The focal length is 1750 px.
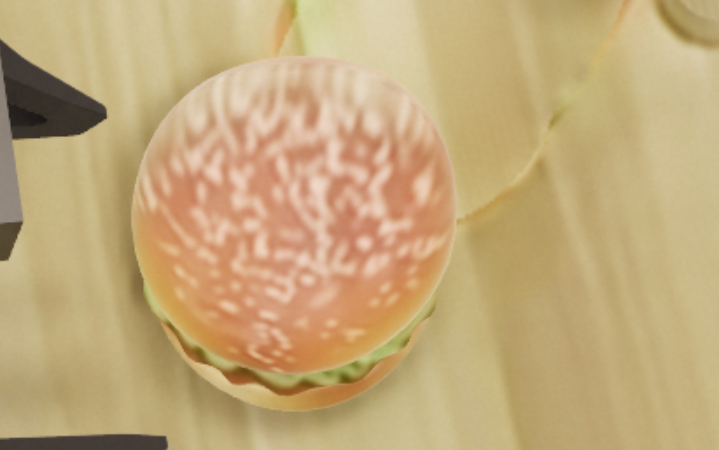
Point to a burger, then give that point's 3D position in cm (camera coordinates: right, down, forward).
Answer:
(317,225), at (-1.1, 0.0, 47.1)

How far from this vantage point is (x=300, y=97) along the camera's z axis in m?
0.485

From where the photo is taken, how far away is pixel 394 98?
49.4cm

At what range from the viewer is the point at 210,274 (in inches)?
18.68

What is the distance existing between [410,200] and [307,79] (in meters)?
0.046

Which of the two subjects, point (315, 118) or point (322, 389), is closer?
point (315, 118)

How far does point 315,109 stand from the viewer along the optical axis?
1.585 feet

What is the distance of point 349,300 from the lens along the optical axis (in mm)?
476

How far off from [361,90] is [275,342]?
75 mm

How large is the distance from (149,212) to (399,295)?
7.3 centimetres

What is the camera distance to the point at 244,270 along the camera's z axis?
0.472 metres

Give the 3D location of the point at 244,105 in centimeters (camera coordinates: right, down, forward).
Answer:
(-3.2, -3.3, 48.5)

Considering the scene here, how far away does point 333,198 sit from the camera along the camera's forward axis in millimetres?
473

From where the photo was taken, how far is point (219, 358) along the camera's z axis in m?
0.510

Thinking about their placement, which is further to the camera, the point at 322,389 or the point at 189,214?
the point at 322,389

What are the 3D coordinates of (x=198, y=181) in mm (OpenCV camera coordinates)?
(-44, -12, 478)

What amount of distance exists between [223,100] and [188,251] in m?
0.044

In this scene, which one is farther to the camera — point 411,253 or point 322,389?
point 322,389
